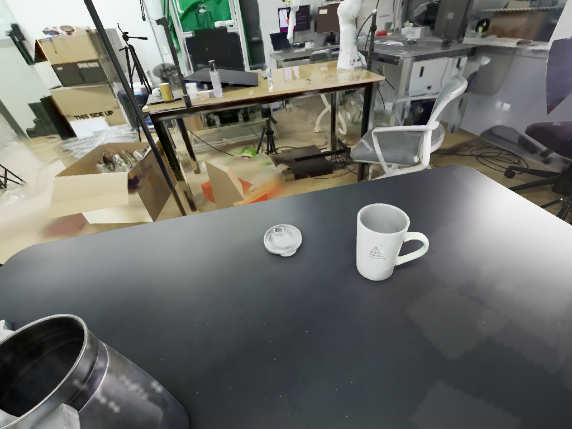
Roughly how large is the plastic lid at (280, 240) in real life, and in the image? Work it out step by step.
Physical size: about 8.6 cm
Endpoints: (263, 240), (301, 240)
Apparent size = 301 - 263 = 38 px
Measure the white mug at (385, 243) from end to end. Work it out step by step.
Physical size: about 12.7 cm
Endpoints: (362, 208), (399, 264)
Apparent size = sqrt((399 - 362)^2 + (264 - 208)^2) = 67 px
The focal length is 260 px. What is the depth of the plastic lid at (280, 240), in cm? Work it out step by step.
Distance from the camera = focal length * physical size / apparent size = 260 * 8.6 / 38 = 58.8 cm
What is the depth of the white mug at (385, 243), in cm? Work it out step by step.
Distance from the camera = focal length * physical size / apparent size = 260 * 12.7 / 67 = 49.3 cm
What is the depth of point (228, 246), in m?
0.605
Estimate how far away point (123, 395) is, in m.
0.228
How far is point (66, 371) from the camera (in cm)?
25.6
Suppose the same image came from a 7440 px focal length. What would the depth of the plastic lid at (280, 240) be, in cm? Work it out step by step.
Distance from the camera = focal length * physical size / apparent size = 7440 * 8.6 / 38 = 1683.8 cm
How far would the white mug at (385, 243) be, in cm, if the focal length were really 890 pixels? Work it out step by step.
Distance from the camera = focal length * physical size / apparent size = 890 * 12.7 / 67 = 168.7 cm
